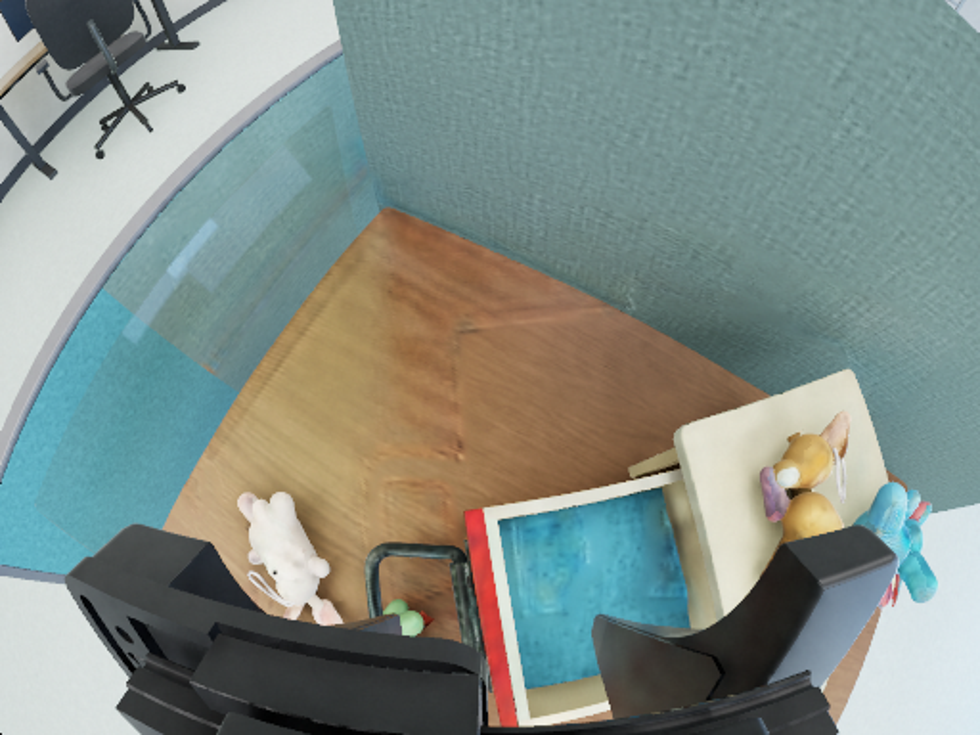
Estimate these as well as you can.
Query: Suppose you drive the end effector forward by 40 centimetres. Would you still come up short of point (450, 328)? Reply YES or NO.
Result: NO
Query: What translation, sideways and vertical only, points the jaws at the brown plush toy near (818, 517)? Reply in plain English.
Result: Move the gripper 14.5 centimetres right and 2.6 centimetres up.
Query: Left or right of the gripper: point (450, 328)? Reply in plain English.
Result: Point (450, 328)? left.
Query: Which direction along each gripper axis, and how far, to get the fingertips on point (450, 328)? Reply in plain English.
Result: Using the gripper's own axes, the move from the fingertips to point (450, 328) is 3.6 centimetres left, 7.2 centimetres up and 20.5 centimetres forward.
